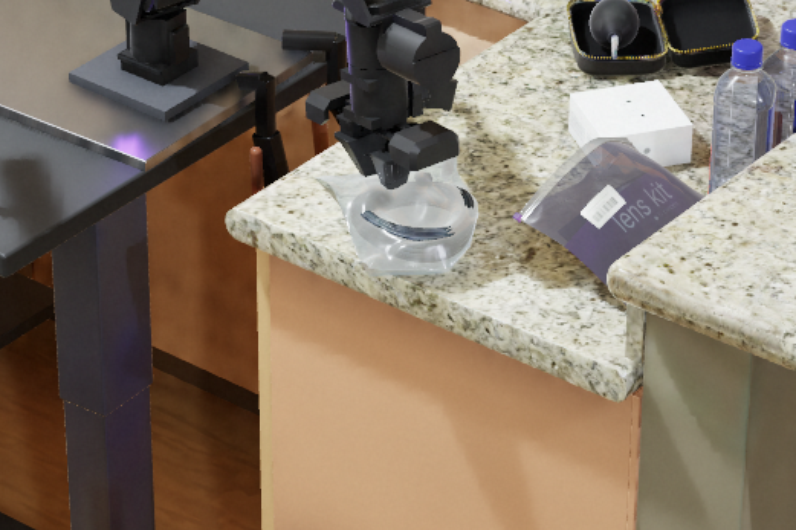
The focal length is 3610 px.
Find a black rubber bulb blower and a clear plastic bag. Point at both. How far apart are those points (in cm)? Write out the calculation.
Black rubber bulb blower: pixel (605, 16), depth: about 392.2 cm
Clear plastic bag: pixel (413, 211), depth: about 359.2 cm
Offset across the image: about 31.6 cm
Depth offset = 392.2 - 359.2 = 33.0 cm
Distance = sqrt(offset across the image^2 + depth offset^2) = sqrt(31.6^2 + 33.0^2) = 45.7 cm
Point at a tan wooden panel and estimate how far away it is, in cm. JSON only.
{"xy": [265, 370], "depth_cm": 381.2}
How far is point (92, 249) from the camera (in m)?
3.845
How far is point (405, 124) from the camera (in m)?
3.574
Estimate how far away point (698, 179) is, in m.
3.724
